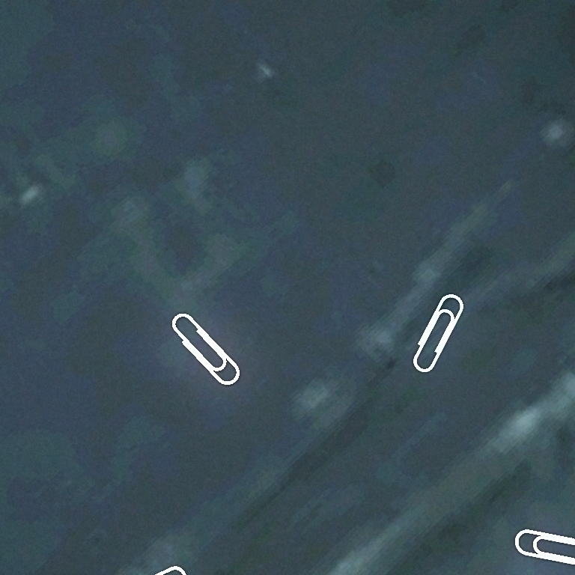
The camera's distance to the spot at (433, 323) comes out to 37.5 centimeters.
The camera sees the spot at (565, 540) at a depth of 35.7 centimeters.
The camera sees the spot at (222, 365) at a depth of 36.6 centimeters.
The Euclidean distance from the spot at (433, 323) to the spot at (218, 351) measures 6.9 centimeters.
